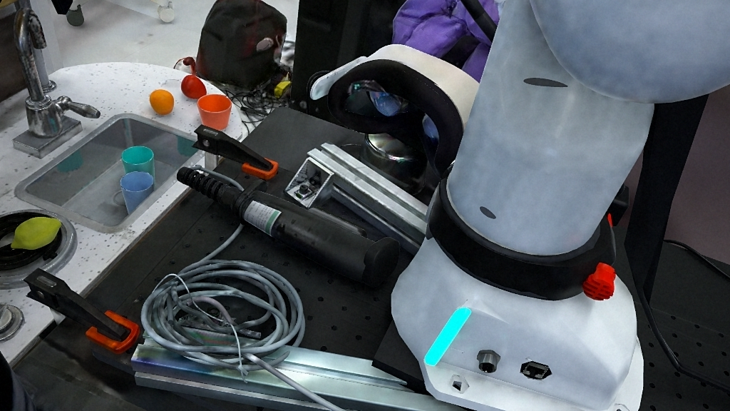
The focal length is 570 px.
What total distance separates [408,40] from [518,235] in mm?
1263

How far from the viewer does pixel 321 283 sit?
575mm

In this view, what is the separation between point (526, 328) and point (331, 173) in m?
0.309

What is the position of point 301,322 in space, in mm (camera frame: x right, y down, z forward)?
(-55, 101, 489)

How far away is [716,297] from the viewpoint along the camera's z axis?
66.3 centimetres

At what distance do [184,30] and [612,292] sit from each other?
7.701 ft

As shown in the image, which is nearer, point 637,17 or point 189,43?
point 637,17

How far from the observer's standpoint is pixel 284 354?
46.4cm

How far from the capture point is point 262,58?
196.3 centimetres

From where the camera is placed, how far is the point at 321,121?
2.639 feet

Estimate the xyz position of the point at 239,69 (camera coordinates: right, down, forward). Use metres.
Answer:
(-0.433, -0.470, 1.957)

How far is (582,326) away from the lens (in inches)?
16.10

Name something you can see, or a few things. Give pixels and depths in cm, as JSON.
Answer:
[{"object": "backpack", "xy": [253, 55], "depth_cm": 195.1}, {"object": "coiled grey cable", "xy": [198, 269], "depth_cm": 52.3}, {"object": "yellow lemon", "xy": [32, 237], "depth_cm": 70.2}, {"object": "faucet", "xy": [33, 25], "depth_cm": 85.0}, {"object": "headset", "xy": [424, 97], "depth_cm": 60.2}]

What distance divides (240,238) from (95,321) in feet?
0.545

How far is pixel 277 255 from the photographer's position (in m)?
0.594

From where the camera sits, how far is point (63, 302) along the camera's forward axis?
1.613ft

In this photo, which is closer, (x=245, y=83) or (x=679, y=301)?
(x=679, y=301)

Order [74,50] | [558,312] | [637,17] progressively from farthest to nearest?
[74,50]
[558,312]
[637,17]
